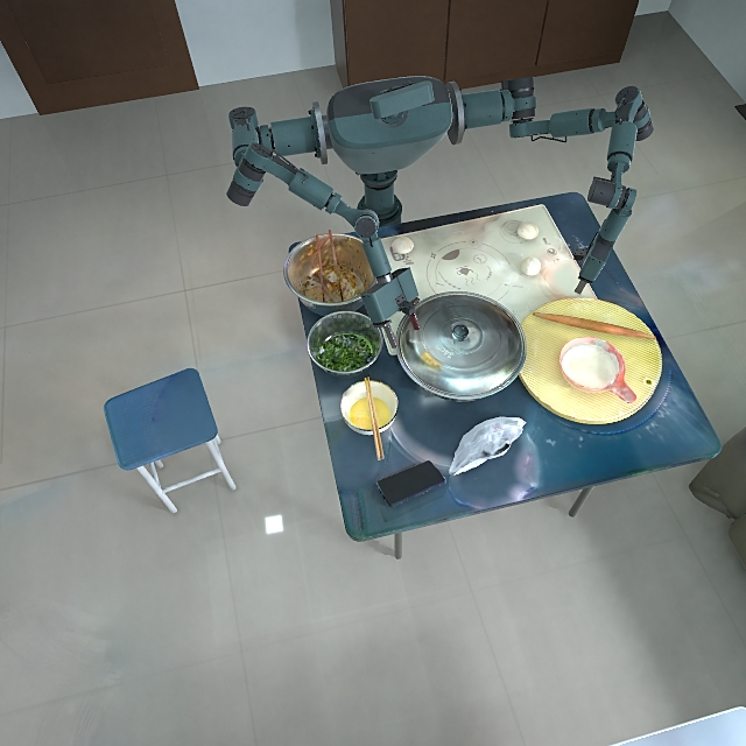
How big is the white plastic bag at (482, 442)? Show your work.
Physical size ≈ 19.9 cm
Opposite edges: (454, 455), (524, 423)
Size in pixels = √((524 - 454)² + (455 - 423)²) = 77 px
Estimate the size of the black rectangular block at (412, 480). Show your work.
Physical size ≈ 15.7 cm
Opposite edges: (382, 495), (438, 469)
Size in pixels = √((438 - 382)² + (495 - 469)²) = 62 px
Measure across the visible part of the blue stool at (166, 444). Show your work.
Physical size ≈ 39.0 cm
Opposite edges: (146, 383), (181, 486)
Size in pixels = √((181 - 146)² + (486 - 383)²) = 109 px
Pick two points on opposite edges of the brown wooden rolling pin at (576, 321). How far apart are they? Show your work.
Physical size ≈ 33.8 cm
Opposite edges: (532, 313), (654, 337)
Size in pixels = √((654 - 532)² + (337 - 313)²) = 124 px
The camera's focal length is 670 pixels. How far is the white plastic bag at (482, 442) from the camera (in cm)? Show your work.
Depth = focal length · physical size / size in pixels = 670 · 19.9 / 77 = 173.2 cm
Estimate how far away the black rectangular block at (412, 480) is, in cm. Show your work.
Depth = focal length · physical size / size in pixels = 670 · 15.7 / 62 = 169.7 cm
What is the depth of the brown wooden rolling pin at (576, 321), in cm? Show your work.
Depth = focal length · physical size / size in pixels = 670 · 33.8 / 124 = 182.6 cm
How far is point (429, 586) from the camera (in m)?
2.308
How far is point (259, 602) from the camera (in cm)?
229.8
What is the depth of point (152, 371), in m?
2.816
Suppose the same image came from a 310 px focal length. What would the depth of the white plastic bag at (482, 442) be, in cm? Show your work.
Depth = focal length · physical size / size in pixels = 310 · 19.9 / 77 = 80.1 cm
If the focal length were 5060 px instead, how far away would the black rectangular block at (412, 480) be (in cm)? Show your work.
Depth = focal length · physical size / size in pixels = 5060 · 15.7 / 62 = 1281.3 cm
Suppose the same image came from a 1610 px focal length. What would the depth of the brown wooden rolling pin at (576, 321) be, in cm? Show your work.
Depth = focal length · physical size / size in pixels = 1610 · 33.8 / 124 = 438.9 cm
